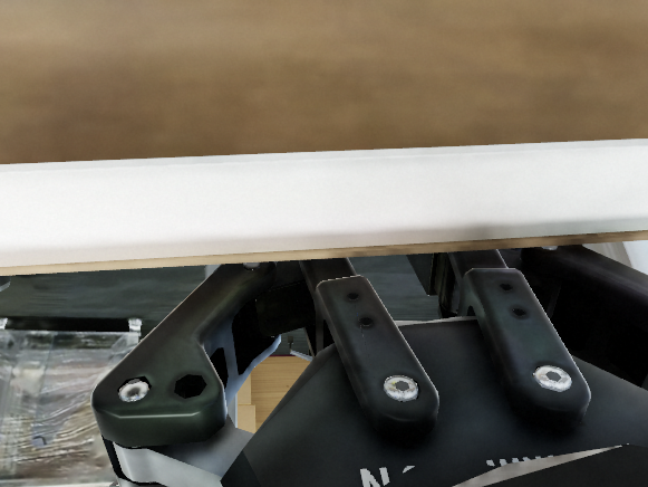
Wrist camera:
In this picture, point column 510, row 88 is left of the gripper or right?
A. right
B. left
A.
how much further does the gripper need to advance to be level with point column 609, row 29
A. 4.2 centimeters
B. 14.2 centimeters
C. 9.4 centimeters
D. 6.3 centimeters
A.
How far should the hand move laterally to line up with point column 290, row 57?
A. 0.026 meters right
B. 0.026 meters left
B.
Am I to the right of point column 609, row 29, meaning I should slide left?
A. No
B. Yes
A.
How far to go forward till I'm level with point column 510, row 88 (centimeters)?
0.8 centimeters.
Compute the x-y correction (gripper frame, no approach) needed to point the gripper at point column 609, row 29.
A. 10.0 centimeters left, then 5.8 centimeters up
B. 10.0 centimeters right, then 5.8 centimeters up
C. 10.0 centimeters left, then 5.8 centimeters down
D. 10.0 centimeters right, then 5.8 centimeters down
B.
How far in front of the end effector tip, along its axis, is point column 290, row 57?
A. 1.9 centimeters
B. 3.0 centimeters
B.
